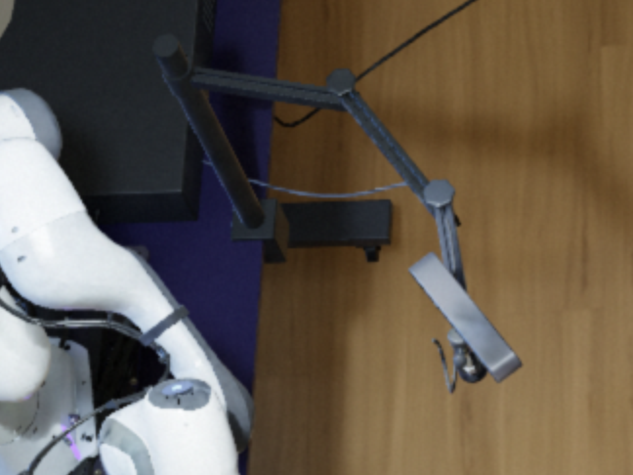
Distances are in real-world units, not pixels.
What is the Euclidean distance between the spot at (495, 393) and the spot at (167, 110)?
0.94 meters

What is the Euclidean distance between the spot at (364, 20) and the spot at (481, 407)?
0.71 meters

What is the Euclidean distance between the spot at (395, 286) and the spot at (610, 313)?
0.34 meters

Of the spot at (395, 286) and the spot at (194, 315), which has the smaller depth?
The spot at (194, 315)

what depth is the spot at (167, 110) at
4.50 meters

For this image, determine the depth of the spot at (364, 20).
5.54 meters

